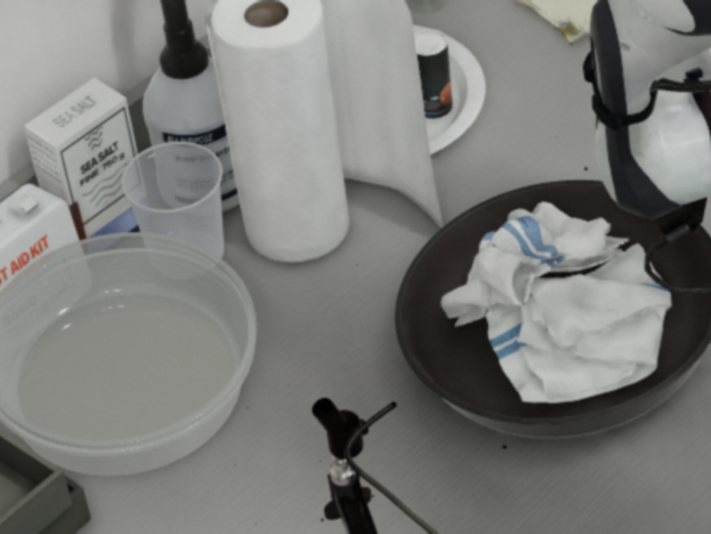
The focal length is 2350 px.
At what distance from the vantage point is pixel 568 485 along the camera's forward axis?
213.3cm

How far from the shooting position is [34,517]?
6.799 ft

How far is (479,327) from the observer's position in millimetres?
2268

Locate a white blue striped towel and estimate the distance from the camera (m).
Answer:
[566,335], 2.163 m

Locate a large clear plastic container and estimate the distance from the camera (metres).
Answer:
[158,375], 2.247 metres

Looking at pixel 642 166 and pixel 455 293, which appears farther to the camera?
pixel 455 293

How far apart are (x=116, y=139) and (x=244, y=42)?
8.47 inches

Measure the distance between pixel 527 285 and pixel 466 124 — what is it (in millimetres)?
346

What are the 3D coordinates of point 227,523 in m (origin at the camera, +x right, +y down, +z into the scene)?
(-0.116, 0.233, 2.137)

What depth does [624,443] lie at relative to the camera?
2.161 metres

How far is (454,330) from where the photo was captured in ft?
7.455

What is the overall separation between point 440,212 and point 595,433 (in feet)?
1.094

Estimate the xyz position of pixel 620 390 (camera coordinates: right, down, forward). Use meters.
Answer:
(0.246, 0.115, 2.181)

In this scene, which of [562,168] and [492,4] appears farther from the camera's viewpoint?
[492,4]

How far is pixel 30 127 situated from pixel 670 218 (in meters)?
0.645

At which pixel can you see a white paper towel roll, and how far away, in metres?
(292, 114), 2.224 metres

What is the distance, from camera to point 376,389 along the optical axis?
223.5 centimetres

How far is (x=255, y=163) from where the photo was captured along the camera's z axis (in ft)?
7.461

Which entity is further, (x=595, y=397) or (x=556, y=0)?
(x=556, y=0)

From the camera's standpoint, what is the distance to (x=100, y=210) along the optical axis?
7.725 feet
